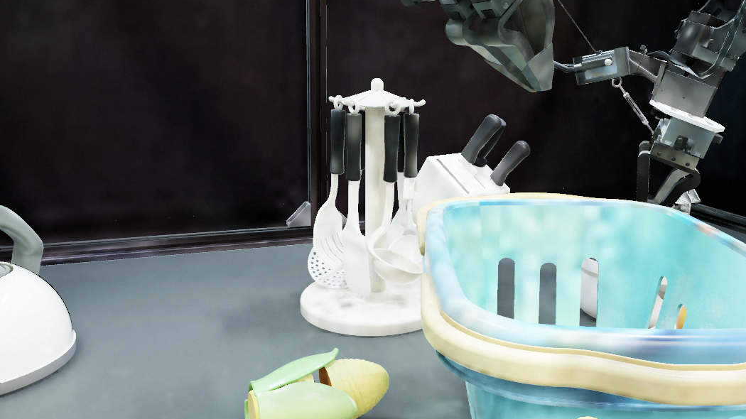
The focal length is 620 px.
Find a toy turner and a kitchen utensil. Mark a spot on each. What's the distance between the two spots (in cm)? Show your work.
Toy turner: at (361, 287), depth ≈ 55.6 cm
Kitchen utensil: at (408, 182), depth ≈ 55.4 cm
Offset across the image ≈ 10.2 cm
Depth offset = 55.6 - 55.4 = 0.2 cm
Straight-line distance = √(offset across the image² + depth offset²) = √(10.2² + 0.2²) = 10.2 cm
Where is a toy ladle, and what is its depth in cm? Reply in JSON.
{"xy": [390, 270], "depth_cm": 53.6}
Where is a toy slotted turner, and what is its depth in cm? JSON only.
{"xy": [326, 229], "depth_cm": 57.6}
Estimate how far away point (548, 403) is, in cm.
23.2
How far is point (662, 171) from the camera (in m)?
1.029
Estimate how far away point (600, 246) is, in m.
0.460
